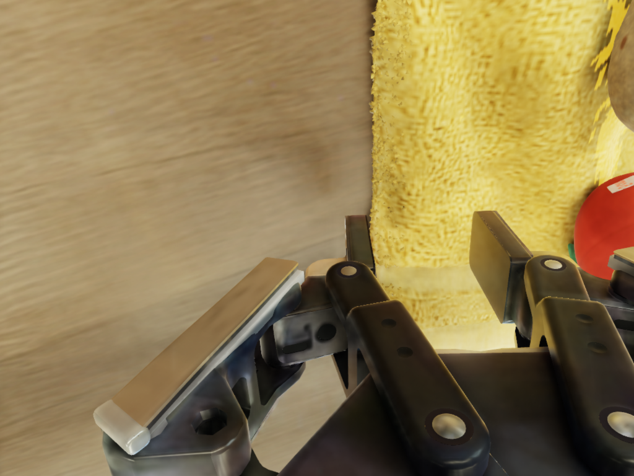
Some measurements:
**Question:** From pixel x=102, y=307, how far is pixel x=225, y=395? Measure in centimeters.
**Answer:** I get 12.2 centimeters.

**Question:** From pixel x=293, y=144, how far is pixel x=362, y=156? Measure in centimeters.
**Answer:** I get 2.6 centimeters.

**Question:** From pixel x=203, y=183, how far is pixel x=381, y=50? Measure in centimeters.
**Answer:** I get 7.5 centimeters.

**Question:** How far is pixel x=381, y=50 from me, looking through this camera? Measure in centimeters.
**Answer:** 15.3 centimeters from the camera.

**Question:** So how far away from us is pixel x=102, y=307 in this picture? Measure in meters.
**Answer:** Somewhere near 0.186 meters.

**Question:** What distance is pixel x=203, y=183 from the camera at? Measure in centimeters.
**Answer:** 16.9 centimeters.

